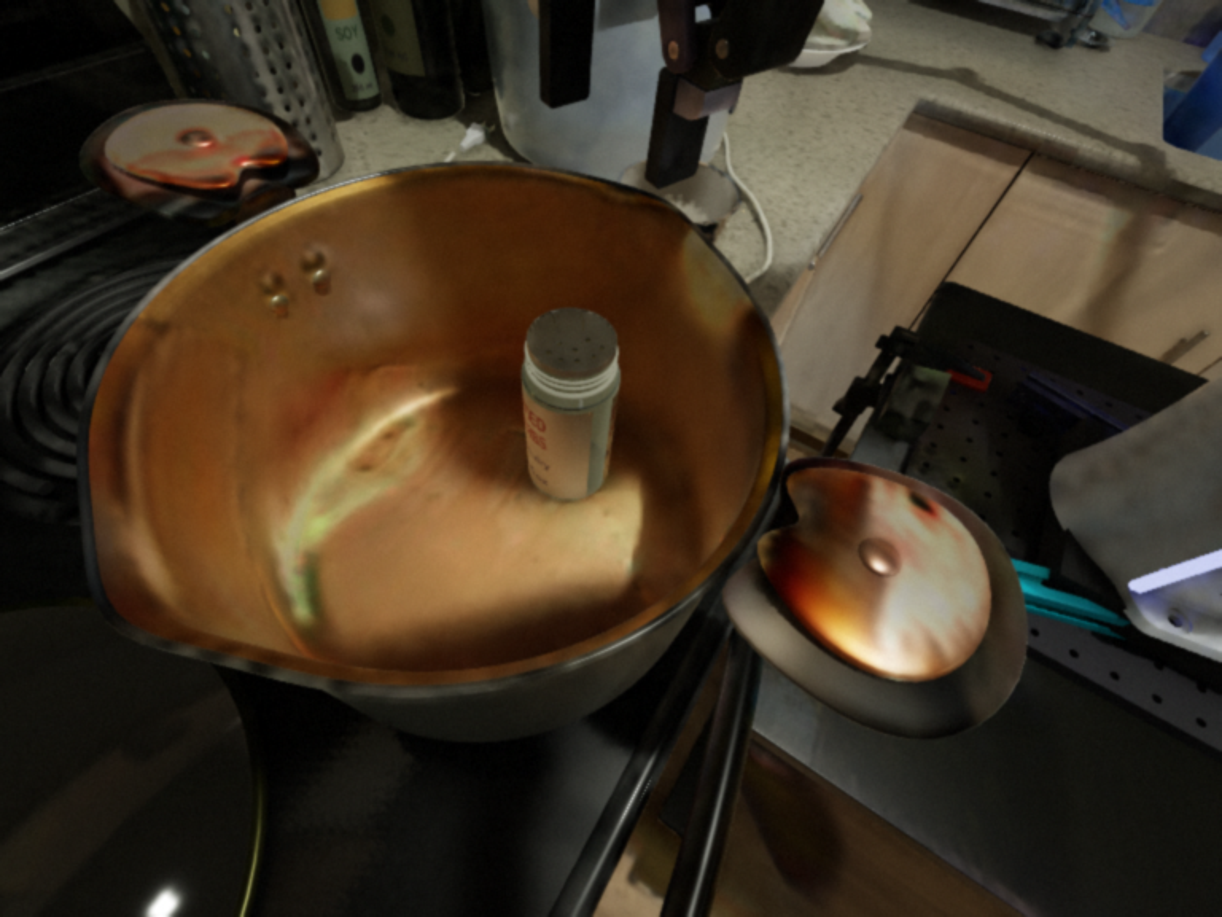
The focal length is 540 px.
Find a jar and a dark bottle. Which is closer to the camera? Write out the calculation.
Jar: pixel (589, 411), depth ≈ 24.4 cm
Dark bottle: pixel (403, 26), depth ≈ 56.6 cm
Compare the depths: 24.4 < 56.6
Closer: jar
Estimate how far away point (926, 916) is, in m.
0.991
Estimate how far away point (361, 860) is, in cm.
22.6
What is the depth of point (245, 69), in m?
0.460
